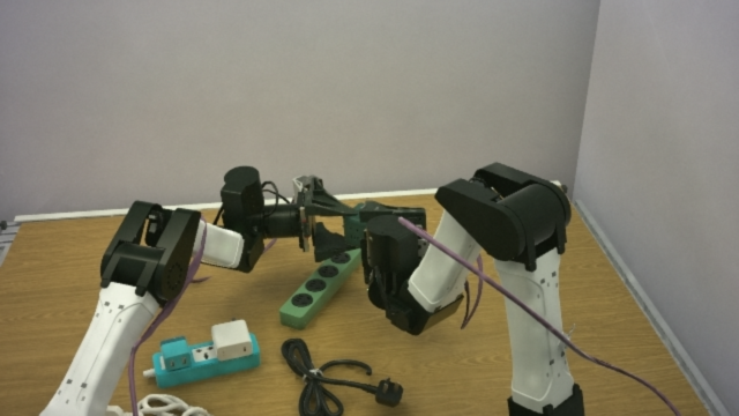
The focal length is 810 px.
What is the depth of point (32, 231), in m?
1.579
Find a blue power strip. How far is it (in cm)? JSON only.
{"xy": [201, 369], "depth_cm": 120.6}
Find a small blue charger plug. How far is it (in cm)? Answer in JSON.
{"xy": [181, 358], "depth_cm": 118.5}
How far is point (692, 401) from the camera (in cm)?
117.4
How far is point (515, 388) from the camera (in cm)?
96.8
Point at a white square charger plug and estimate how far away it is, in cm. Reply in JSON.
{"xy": [225, 347], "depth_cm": 119.7}
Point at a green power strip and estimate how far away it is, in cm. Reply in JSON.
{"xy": [320, 295], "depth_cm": 135.0}
